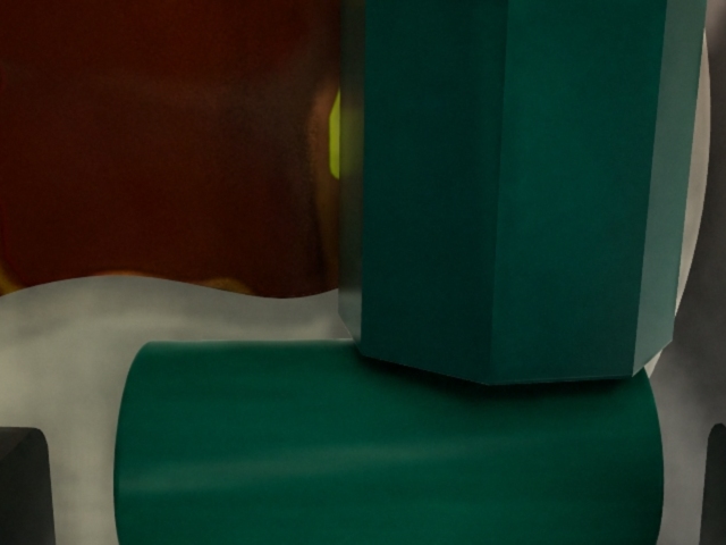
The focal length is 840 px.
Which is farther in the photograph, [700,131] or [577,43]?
[700,131]

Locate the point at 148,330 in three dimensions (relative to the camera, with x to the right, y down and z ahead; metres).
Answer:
(-0.030, 0.008, 0.117)

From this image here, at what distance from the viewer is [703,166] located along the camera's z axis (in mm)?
116

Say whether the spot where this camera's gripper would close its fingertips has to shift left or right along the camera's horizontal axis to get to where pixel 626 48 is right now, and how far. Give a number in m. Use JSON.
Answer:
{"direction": "right", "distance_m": 0.023}

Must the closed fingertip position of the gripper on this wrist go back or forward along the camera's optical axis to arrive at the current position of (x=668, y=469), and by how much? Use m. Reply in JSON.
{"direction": "forward", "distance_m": 0.036}

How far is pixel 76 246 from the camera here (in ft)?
0.326

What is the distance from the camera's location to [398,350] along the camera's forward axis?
0.300ft

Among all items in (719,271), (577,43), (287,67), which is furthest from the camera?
(719,271)

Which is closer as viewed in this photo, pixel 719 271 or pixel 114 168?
pixel 114 168

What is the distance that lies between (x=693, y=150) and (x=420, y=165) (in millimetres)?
49

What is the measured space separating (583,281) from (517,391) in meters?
0.016

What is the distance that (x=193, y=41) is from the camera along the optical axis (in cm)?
9.9

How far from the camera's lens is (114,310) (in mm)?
115

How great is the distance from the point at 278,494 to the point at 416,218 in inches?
1.31

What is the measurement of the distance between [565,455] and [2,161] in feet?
0.232

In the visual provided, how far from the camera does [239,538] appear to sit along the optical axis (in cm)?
9.2

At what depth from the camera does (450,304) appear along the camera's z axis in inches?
3.42

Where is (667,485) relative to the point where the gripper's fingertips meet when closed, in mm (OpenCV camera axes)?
(51, 12, 37)

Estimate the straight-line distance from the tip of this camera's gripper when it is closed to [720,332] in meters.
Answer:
0.069

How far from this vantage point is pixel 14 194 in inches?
3.78

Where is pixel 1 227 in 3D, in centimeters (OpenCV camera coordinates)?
(-4.2, -0.5, 9.6)

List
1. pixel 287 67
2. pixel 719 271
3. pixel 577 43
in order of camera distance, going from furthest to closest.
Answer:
pixel 719 271, pixel 287 67, pixel 577 43

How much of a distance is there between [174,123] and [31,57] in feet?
0.056

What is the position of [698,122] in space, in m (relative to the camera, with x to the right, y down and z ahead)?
(0.045, -0.020, 0.114)

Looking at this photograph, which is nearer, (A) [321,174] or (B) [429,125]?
(B) [429,125]

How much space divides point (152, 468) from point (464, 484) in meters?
0.034

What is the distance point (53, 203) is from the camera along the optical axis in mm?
98
